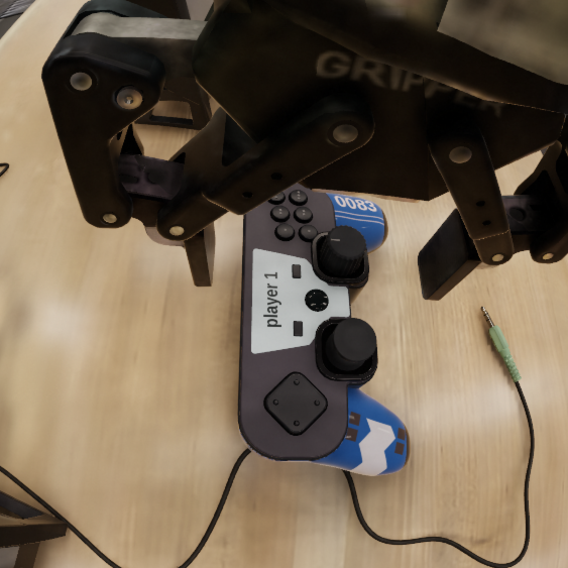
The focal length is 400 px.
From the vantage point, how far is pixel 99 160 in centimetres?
8.2

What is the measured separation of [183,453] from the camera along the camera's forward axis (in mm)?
183

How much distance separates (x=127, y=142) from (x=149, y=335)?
0.127 metres

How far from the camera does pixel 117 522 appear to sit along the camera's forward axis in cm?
16.3

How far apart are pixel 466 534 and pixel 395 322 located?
128 mm

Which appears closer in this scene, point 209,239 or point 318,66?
point 318,66

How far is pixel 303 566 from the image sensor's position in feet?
0.539

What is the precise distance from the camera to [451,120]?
7.2cm

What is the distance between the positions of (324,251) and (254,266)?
3.3cm

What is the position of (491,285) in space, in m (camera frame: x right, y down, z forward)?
(0.140, -0.003, 0.249)

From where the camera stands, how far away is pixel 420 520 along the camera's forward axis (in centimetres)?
18.0

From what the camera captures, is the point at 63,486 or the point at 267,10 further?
the point at 63,486

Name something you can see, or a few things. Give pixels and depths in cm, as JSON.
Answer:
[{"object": "gamepad", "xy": [297, 419], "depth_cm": 15.6}, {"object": "black cable", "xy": [225, 492], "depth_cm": 17.4}]

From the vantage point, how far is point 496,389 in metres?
0.217

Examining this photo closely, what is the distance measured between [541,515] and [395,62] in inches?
10.22

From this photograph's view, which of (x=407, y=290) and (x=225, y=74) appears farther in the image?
(x=407, y=290)

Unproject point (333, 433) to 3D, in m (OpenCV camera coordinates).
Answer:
(0.021, 0.060, 0.157)

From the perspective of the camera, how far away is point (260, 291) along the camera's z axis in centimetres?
18.1
